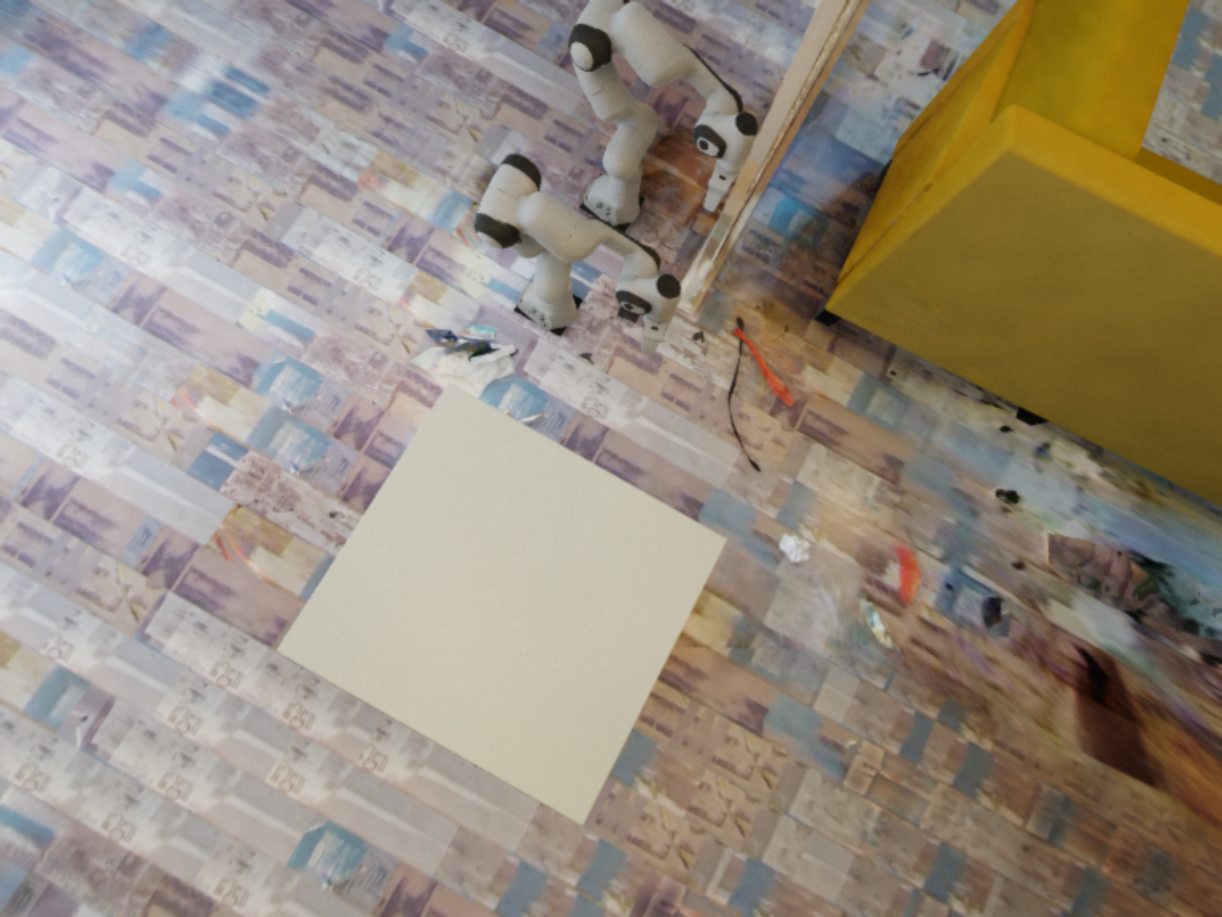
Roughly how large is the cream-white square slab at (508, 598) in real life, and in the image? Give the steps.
Real size ~ 62.9 cm
Opposite edges: (362, 515), (655, 682)
Apparent size = sqrt((655 - 362)**2 + (682 - 515)**2) = 337 px
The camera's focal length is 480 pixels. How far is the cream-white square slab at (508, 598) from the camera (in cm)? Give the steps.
Distance = focal length * real size / apparent size = 480 * 62.9 / 337 = 89.6 cm
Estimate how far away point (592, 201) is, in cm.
186.0
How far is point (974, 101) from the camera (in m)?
1.305
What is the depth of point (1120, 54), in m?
1.046
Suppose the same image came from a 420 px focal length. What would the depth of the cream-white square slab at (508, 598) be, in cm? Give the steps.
Distance = focal length * real size / apparent size = 420 * 62.9 / 337 = 78.4 cm
